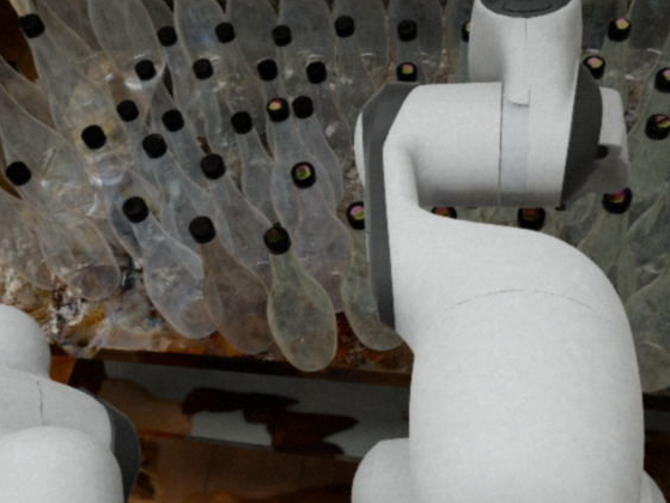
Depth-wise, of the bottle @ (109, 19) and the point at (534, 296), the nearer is the point at (534, 296).
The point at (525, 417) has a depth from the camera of 32.6 cm.
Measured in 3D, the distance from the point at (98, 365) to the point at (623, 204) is 114.5 cm.
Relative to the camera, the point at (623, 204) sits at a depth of 87.7 cm.
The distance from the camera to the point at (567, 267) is 40.3 cm.
